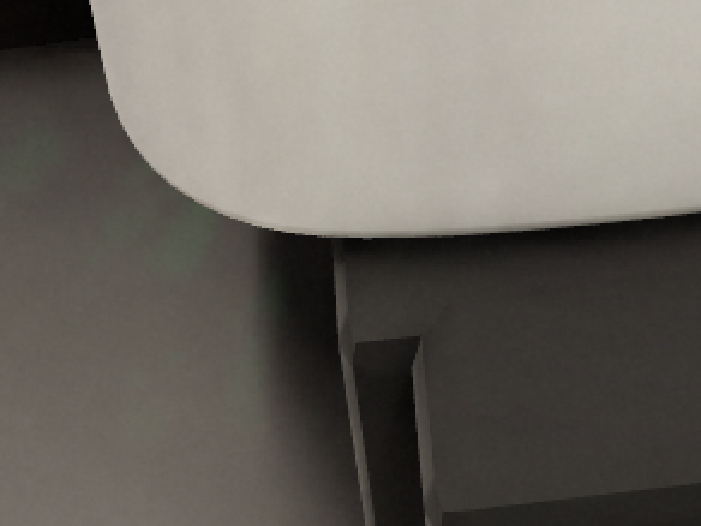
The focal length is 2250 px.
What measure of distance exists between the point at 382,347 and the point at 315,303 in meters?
0.081

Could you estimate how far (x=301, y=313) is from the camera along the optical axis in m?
0.384

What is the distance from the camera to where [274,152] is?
0.302 meters

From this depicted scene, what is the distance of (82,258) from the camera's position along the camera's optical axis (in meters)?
0.399

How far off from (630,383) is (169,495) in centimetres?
9.8

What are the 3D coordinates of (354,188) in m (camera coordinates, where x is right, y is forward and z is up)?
(0.000, 0.304, 0.010)

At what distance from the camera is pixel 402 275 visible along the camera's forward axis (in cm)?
31.0

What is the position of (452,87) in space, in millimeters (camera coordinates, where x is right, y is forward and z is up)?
(13, 290, 23)

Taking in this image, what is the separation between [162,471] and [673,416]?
0.349 ft

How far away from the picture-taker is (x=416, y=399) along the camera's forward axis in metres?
0.302

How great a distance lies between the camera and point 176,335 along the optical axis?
1.262ft

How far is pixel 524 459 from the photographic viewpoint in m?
0.286

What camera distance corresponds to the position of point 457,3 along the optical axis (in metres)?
0.280

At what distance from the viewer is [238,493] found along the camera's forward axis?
36.1cm

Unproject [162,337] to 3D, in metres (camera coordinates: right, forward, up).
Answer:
(-0.032, 0.385, -0.013)

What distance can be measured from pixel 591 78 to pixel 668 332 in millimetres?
36

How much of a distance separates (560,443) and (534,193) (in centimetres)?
3.6
